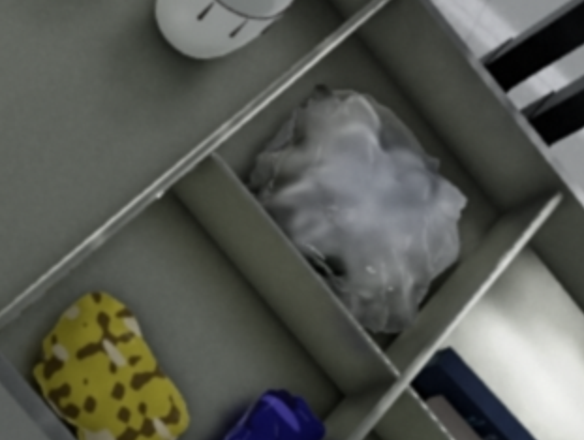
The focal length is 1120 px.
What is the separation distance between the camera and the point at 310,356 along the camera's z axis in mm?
757

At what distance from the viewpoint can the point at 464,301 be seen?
0.758m

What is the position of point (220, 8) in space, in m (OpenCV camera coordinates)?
(-0.045, -0.133, 0.710)

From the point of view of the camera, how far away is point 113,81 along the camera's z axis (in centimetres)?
74.6

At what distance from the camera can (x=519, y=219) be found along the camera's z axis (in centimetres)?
84.0

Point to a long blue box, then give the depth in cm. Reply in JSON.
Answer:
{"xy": [489, 420], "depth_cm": 77.3}

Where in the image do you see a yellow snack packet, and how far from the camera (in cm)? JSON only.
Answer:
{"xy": [89, 354], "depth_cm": 64.7}

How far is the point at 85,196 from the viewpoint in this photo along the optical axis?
27.90 inches

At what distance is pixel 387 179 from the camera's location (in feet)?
2.575

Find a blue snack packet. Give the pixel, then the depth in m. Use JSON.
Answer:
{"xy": [292, 431], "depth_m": 0.691}

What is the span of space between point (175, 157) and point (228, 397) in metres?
0.164

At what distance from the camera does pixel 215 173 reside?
70.1 cm

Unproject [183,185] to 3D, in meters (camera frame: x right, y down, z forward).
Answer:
(-0.071, -0.023, 0.730)

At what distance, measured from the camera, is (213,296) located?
0.733 metres
